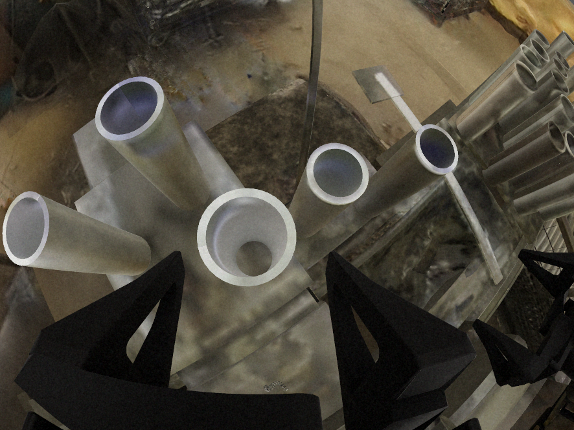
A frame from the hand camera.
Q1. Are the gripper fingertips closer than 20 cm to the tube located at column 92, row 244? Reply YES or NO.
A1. YES.

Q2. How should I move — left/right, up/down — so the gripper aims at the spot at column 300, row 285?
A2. Before approaching the spot at column 300, row 285, the arm must first move 4.5 cm to the right and 13.0 cm down.

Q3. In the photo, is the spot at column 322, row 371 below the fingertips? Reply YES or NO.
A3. YES.

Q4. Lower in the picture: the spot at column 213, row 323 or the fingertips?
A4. In the picture, the spot at column 213, row 323 appears lower than the fingertips.

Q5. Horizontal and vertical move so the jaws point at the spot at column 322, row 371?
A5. You point straight at the spot at column 322, row 371 after moving 7.2 cm to the right and 21.2 cm down.

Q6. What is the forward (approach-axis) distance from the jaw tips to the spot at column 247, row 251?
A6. In the pointing direction, the distance still to close between the jaws and the spot at column 247, row 251 is 12.8 cm.

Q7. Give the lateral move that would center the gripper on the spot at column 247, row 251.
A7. The lateral move that lines the hand up with the spot at column 247, row 251 is 1.0 cm to the left.

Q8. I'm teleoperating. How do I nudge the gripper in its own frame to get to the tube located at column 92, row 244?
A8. Measured from the fingertips in gripper coordinates, the tube located at column 92, row 244 lies 11.6 cm to the left, 2.7 cm down and 3.9 cm forward.

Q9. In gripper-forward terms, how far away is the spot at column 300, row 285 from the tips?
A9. For the fingertips to be even with the spot at column 300, row 285, the arm must advance 10.1 cm.

